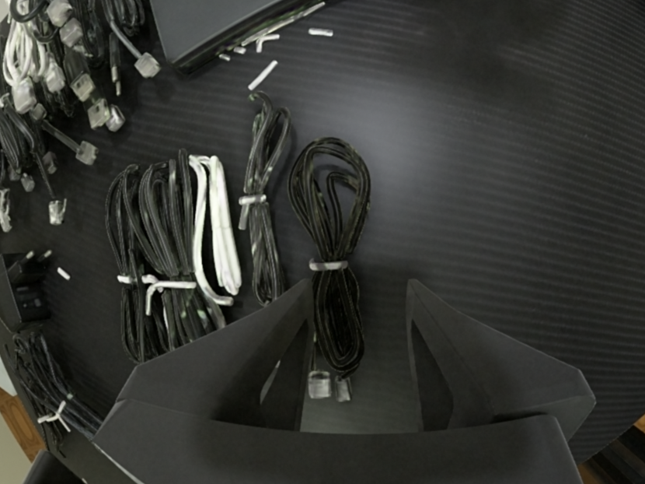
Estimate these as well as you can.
Align with the tied black cable at (259, 211): left or right?
I'd say left.
how far to strafe and how far to raise or lower to aim at the black power adapter at (14, 292)
Report lengths in meters. Roughly is fine.
0.23 metres to the left and 0.04 metres down.
Quick one: lateral offset from the jaws to pixel (624, 1) (meters)? Roughly is fine.
Approximately 0.19 metres to the right.
In the image from the wrist camera, what shift lines the gripper up on pixel (458, 189) (meters)? Roughly is fine.
Slide 0.05 metres to the right and 0.02 metres up.
Checking: how far is the tied black cable at (259, 211) from my camera right now (meters)? Roughly is fine.
Close to 0.15 metres.
